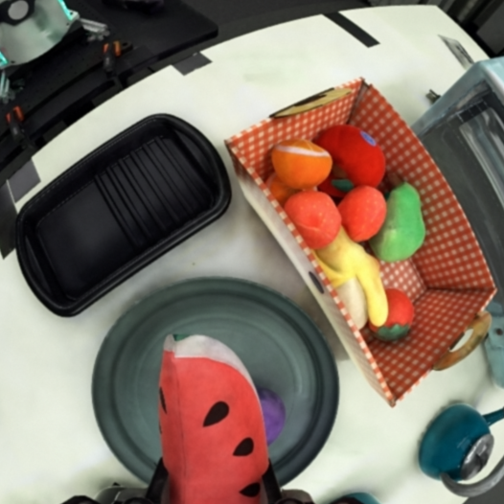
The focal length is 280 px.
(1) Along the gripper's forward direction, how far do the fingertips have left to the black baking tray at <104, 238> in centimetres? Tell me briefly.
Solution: 16.6 centimetres or so.
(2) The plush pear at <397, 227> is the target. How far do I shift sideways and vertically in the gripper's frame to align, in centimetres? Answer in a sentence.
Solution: It's 17.6 centimetres right and 15.6 centimetres up.
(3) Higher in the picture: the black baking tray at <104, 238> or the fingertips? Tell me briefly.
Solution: The black baking tray at <104, 238> is higher in the picture.
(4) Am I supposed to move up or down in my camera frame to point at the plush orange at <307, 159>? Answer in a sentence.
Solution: That's a move up.
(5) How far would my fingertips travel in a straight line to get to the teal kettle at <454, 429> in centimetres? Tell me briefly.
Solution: My estimate: 34.5 centimetres.
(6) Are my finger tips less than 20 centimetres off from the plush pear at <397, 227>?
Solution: No.
